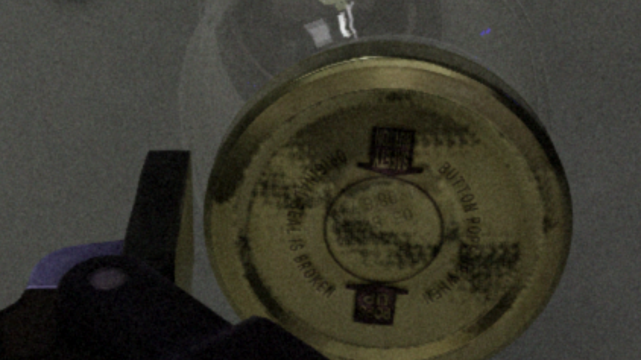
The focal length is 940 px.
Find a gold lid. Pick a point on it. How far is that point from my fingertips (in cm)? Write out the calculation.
Where the fingertips would meet: pixel (434, 170), depth ≈ 17.0 cm
Gold lid: pixel (439, 169), depth ≈ 16.4 cm
Ahead = object depth − fingertip depth = 16.4 − 17.0 = -0.6 cm
Right of the fingertips ≈ 0.0 cm
Down from the fingertips ≈ -0.1 cm
Straight-line distance = √(ahead² + right² + down²) = √((-0.6)² + 0.0² + (-0.1)²) = 0.6 cm
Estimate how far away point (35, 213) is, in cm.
35.7
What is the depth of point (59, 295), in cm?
10.8
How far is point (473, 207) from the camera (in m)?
0.166
